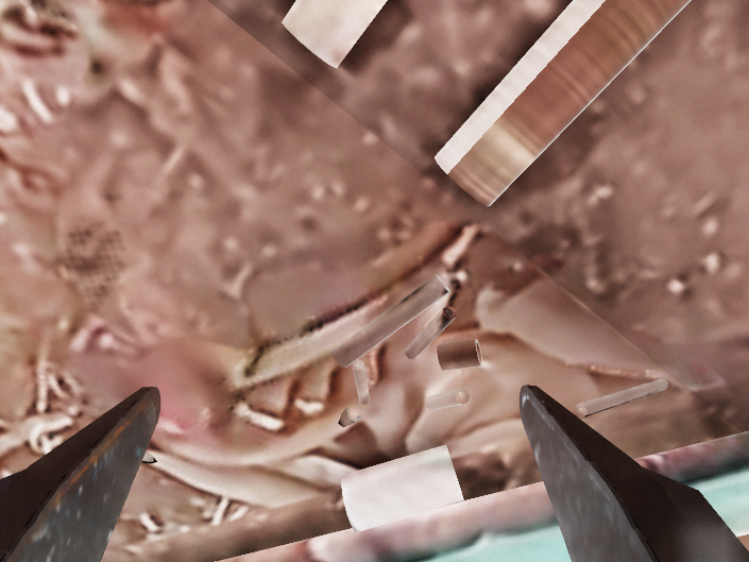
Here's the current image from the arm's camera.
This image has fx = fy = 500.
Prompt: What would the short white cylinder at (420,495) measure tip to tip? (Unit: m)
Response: About 0.043m, I think.

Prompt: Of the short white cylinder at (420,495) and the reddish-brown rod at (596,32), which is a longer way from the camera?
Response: My answer is the short white cylinder.

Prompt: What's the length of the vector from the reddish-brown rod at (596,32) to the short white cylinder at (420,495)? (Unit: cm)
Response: Approximately 16.0cm.

